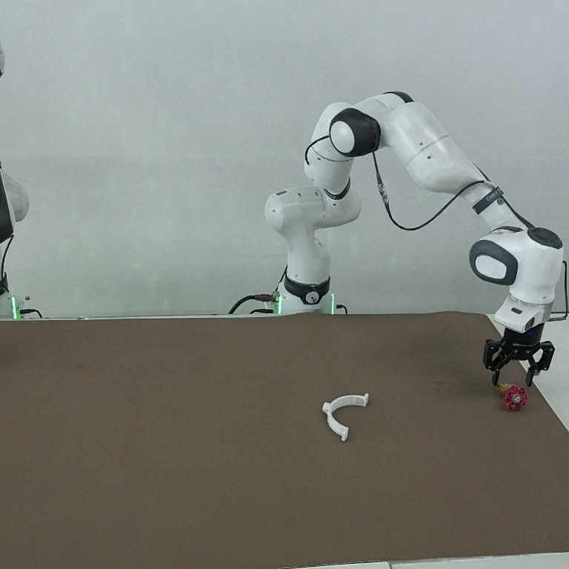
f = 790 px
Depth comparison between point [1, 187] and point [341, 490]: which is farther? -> Point [1, 187]
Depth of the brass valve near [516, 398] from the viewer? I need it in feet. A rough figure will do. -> 5 ft
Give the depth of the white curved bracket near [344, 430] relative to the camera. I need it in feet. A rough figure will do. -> 5 ft
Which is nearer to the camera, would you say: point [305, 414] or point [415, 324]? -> Point [305, 414]
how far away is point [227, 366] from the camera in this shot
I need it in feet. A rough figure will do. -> 6 ft
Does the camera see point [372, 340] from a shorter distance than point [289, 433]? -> No
